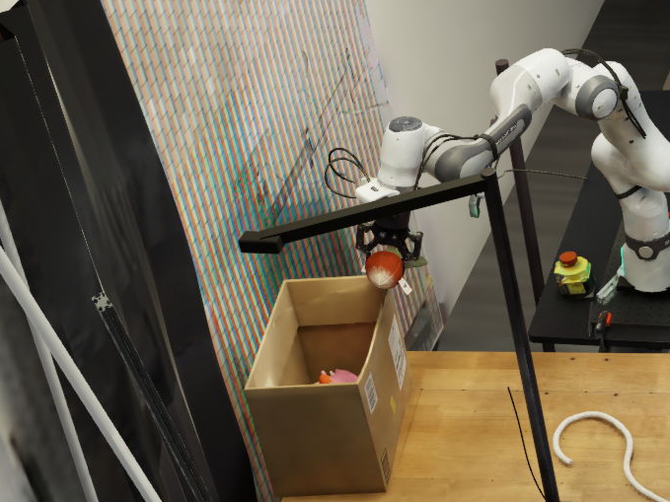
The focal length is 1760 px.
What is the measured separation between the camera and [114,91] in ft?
11.72

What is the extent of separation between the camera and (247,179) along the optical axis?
435.3 centimetres

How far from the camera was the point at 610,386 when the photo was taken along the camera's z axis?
401.3 centimetres

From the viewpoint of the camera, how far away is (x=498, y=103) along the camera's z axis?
3.77m

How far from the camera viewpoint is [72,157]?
134.96 inches

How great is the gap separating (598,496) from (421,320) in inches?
72.70

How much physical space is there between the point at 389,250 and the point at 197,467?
0.64 meters

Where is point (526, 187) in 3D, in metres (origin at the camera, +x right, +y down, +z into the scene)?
(0.508, -0.167, 4.677)

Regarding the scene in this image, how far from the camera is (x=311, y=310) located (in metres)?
4.09

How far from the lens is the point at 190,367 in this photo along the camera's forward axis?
3.88m

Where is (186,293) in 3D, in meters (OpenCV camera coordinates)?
(-0.323, 0.092, 3.825)

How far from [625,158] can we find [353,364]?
800mm

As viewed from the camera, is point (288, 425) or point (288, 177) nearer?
point (288, 425)

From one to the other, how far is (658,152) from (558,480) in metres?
0.81

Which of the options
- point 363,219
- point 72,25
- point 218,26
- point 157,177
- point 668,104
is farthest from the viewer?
point 668,104

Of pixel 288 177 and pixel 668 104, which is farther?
pixel 668 104

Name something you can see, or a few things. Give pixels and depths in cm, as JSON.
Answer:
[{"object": "radish plush", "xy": [381, 274], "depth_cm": 378.4}, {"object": "white rope", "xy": [627, 464], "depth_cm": 376.8}, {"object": "cardboard box", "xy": [320, 419], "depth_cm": 377.1}, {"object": "emergency stop button", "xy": [576, 273], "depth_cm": 436.8}]

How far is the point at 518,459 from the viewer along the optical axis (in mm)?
3872
